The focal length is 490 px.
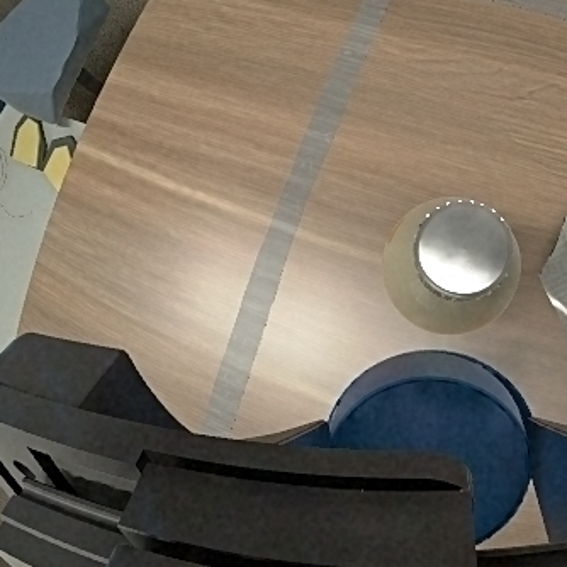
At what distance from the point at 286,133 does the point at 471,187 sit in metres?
0.144

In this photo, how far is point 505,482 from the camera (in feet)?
0.433

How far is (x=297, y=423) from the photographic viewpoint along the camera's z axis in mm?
347

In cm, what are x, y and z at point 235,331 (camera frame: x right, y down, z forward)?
(-3.6, 3.6, 36.2)

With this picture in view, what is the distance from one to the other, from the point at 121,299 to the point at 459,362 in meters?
0.303

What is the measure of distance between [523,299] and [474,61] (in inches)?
7.23

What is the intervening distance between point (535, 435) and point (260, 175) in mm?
281

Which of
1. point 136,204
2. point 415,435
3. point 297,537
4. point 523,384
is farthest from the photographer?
point 136,204

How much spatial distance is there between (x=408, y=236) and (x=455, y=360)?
5.7 cm

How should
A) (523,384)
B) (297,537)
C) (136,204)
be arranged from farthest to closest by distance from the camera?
(136,204) > (523,384) > (297,537)

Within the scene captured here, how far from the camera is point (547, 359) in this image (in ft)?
0.985

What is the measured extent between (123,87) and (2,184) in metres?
0.962

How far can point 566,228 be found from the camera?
0.291 meters

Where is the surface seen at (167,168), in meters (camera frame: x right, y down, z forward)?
(-0.097, -0.088, 0.386)

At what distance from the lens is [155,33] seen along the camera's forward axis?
401 mm

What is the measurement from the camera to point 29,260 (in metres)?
1.110

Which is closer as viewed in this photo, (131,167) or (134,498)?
(134,498)

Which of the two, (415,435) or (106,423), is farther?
(415,435)

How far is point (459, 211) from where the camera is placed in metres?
0.149

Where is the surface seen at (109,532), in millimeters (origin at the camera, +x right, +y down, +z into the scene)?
(-19, 25, 44)

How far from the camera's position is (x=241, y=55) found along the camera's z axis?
37.4cm

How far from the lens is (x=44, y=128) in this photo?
1.122m

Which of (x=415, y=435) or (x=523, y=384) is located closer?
(x=415, y=435)
